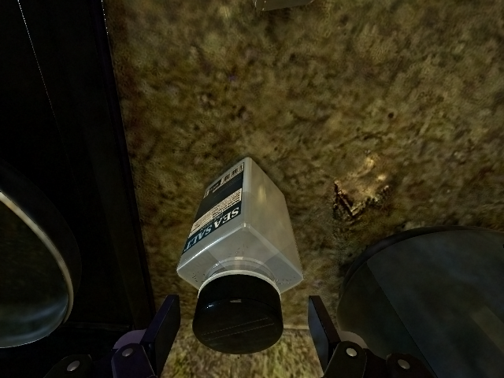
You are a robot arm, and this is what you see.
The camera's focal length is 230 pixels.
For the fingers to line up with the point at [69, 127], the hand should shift 144 mm left.
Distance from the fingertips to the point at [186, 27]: 227 mm.
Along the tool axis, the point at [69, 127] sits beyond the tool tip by 52 mm.
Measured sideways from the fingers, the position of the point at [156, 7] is 77 mm left.
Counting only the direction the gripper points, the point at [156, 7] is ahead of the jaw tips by 76 mm.
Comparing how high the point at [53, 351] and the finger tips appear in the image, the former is lower.
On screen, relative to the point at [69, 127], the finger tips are lower.
